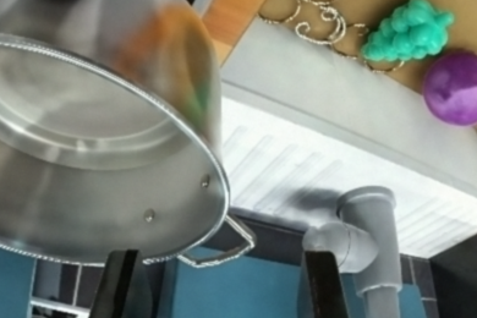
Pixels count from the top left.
The side-to-side move that centers the gripper on the green toy grapes is 124 mm to the right.
The lateral offset of the silver pot at 77,85 from the gripper fingertips is 66 mm to the left.
From the lens, the green toy grapes is about 244 mm away.
Measured at the fingertips, my distance to the grey faucet at 373,204 is 220 mm.
The silver pot at 77,85 lies ahead of the gripper tips, along the gripper axis, by 89 mm.
